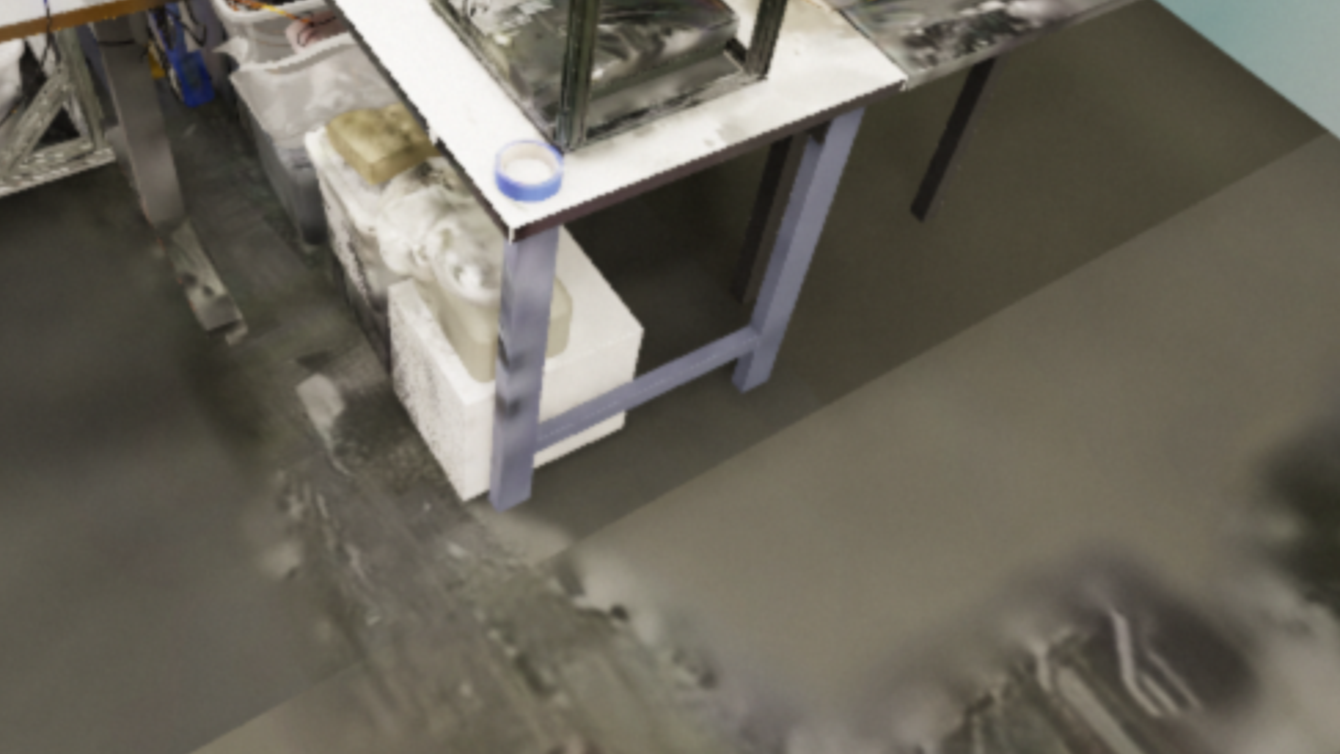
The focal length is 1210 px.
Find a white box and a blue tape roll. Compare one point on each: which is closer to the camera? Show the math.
White box: at (427, 367), depth ≈ 226.3 cm
Blue tape roll: at (532, 147), depth ≈ 175.4 cm
Compare the depths: 175.4 < 226.3
Closer to the camera: blue tape roll
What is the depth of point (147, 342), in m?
2.54
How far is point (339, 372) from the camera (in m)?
2.56
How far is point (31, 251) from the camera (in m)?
2.65
